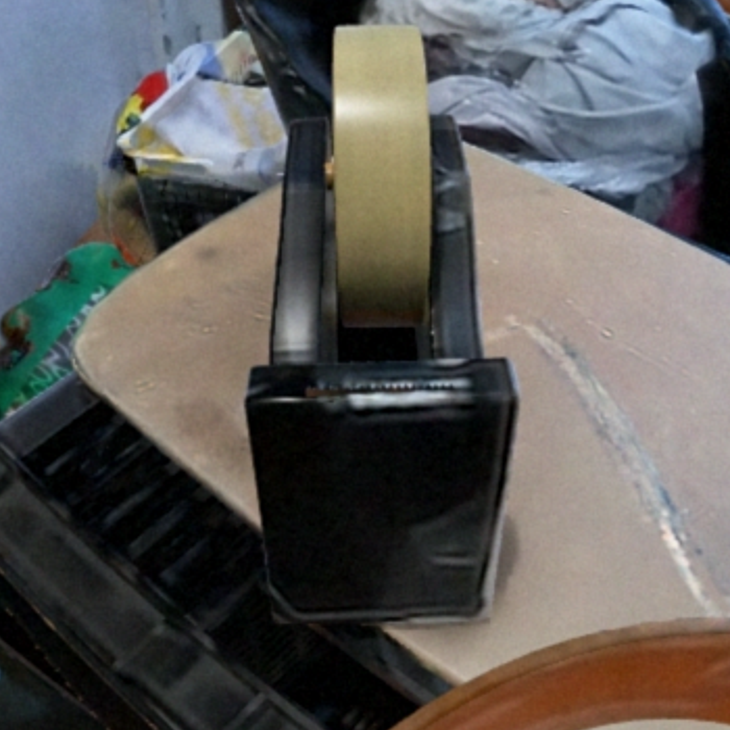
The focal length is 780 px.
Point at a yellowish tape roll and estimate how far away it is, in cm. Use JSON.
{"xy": [397, 90], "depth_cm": 18.5}
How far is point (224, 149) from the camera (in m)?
0.829
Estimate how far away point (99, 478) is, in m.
0.253
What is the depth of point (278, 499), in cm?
17.7
